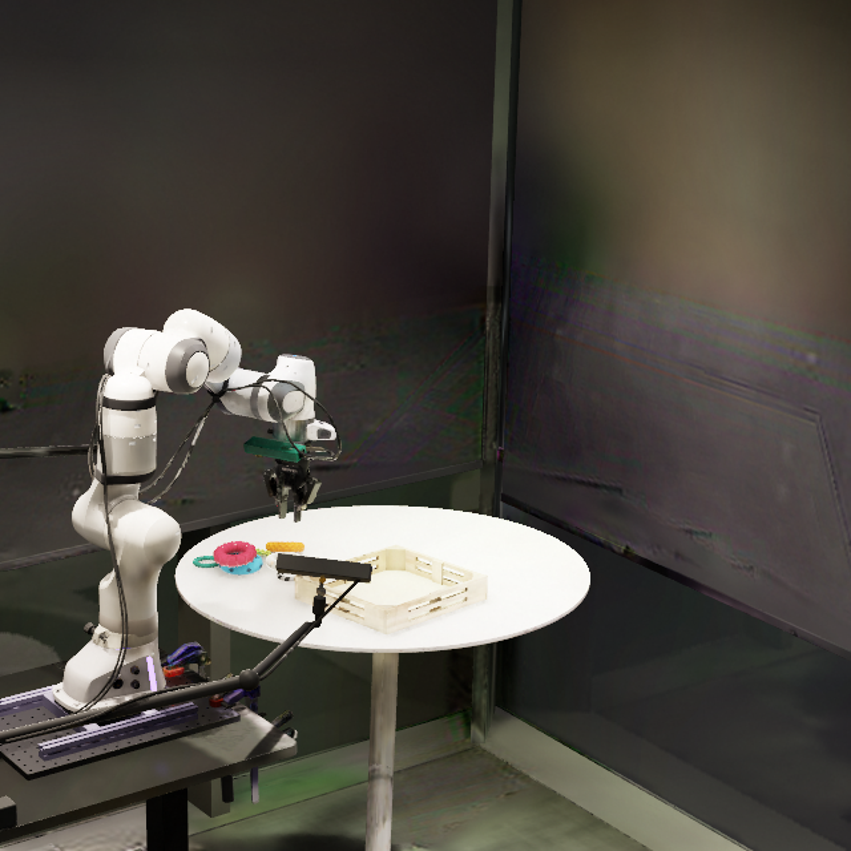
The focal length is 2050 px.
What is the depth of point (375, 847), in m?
4.725
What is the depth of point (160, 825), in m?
4.145
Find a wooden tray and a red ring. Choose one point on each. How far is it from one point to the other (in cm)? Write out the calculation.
Wooden tray: at (384, 609), depth ~ 418.6 cm
Red ring: at (232, 560), depth ~ 448.9 cm
Difference in the image plane ~ 35.0 cm
Depth difference = 448.9 - 418.6 = 30.3 cm
Straight-line distance = sqrt(difference in the image plane**2 + depth difference**2) = sqrt(35.0**2 + 30.3**2) = 46.3 cm
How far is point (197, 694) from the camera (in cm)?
355.4
